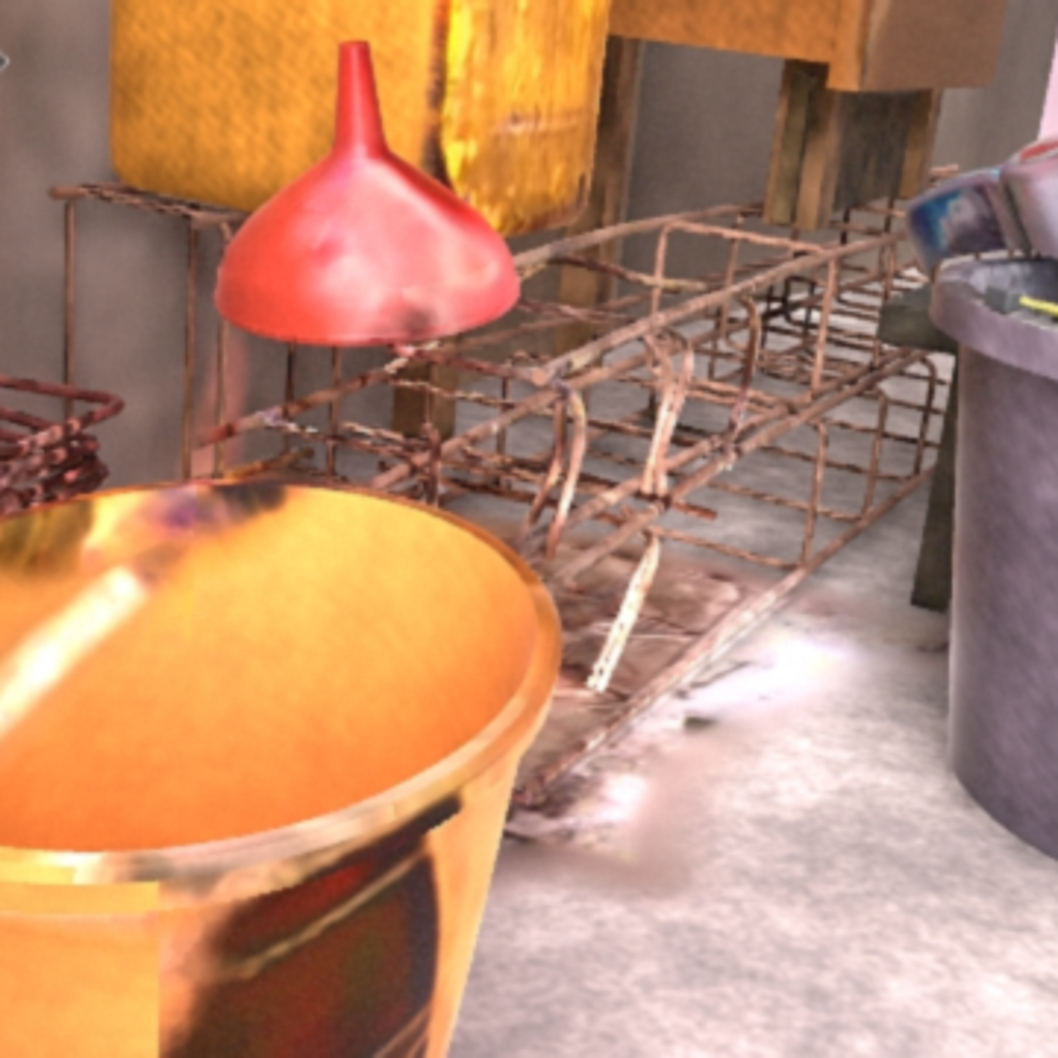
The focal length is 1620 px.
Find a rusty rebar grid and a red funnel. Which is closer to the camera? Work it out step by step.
Rusty rebar grid: at (653, 468), depth ≈ 83.7 cm
Red funnel: at (360, 245), depth ≈ 74.9 cm
Comparison: 74.9 < 83.7
Answer: red funnel
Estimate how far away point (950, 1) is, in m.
1.170
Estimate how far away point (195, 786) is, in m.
0.582
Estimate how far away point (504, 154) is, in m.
0.905
